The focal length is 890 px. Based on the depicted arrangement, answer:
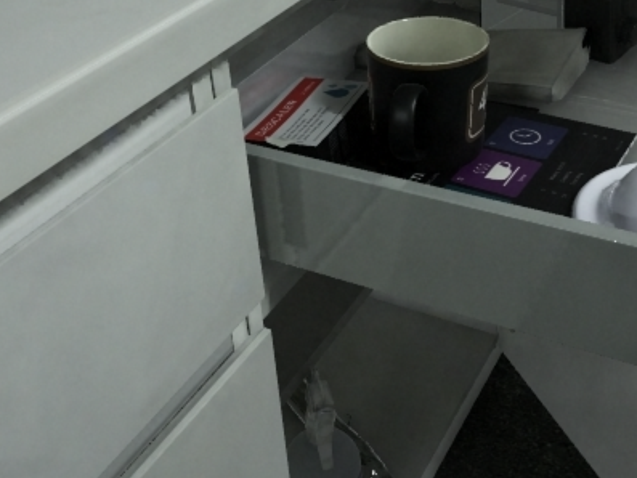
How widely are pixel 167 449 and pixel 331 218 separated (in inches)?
6.97

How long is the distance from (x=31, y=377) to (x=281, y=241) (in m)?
0.230

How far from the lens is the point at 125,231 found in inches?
18.37

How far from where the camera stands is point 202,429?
580 mm

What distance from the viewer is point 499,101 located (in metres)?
0.775

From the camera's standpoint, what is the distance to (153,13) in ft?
1.498

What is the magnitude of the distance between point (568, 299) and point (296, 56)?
333 mm

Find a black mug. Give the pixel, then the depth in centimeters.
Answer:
(406,101), 59.7 centimeters

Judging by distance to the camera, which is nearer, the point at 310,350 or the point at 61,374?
the point at 61,374

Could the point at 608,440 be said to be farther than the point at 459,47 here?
Yes

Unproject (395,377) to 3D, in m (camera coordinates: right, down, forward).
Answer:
(0.110, 0.197, 1.269)

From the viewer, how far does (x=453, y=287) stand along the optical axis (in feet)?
1.856

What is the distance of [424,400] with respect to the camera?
123.0cm

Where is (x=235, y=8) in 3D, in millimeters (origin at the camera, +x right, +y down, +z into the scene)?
(-46, -128, 495)

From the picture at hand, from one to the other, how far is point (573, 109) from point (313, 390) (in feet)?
1.204

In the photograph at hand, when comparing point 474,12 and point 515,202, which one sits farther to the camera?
point 474,12

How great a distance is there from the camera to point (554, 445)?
1.348 meters

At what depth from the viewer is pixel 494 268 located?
1.773ft
